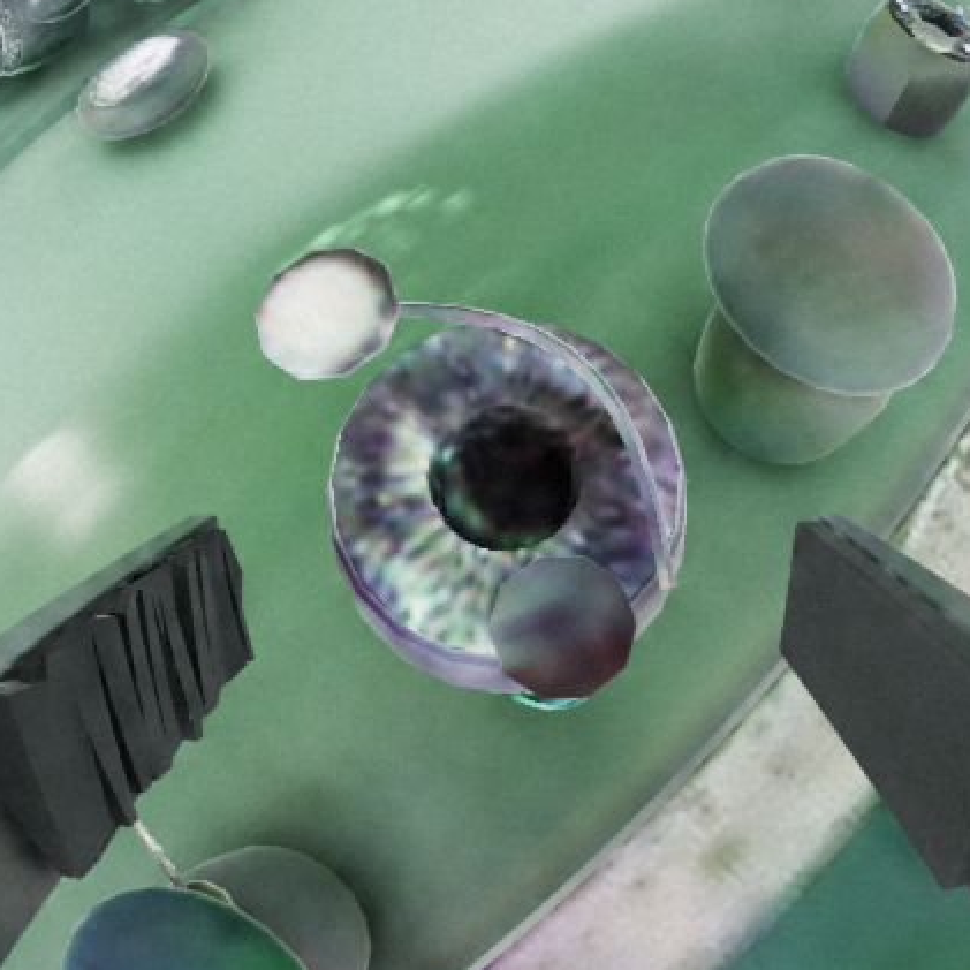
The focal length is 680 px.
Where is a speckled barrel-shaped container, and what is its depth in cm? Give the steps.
Position in the image: (459, 455)
Edge pixels: (390, 647), (516, 320)
Span in pixels = sqrt((516 - 390)^2 + (647 - 320)^2) = 350 px
Real span: about 4.3 cm
Distance = focal length * real span / span in pixels = 680 * 4.3 / 350 = 8.4 cm
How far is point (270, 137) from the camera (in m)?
0.212
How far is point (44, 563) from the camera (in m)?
0.172
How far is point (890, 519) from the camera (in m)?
0.180
